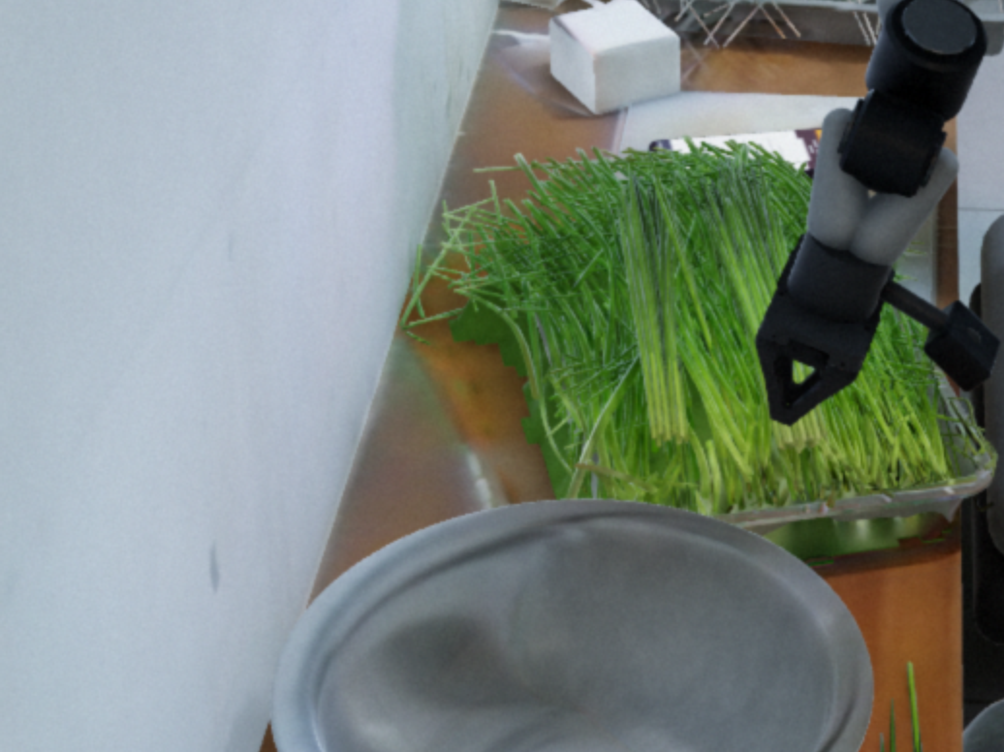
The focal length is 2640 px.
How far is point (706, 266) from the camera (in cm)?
192.5
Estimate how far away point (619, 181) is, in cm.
204.3
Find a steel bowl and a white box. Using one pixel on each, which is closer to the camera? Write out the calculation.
Steel bowl: at (508, 661), depth: about 165.9 cm
White box: at (615, 62), depth: about 228.2 cm
Depths: 165.9 < 228.2
Answer: steel bowl
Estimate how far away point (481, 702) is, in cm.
164.3
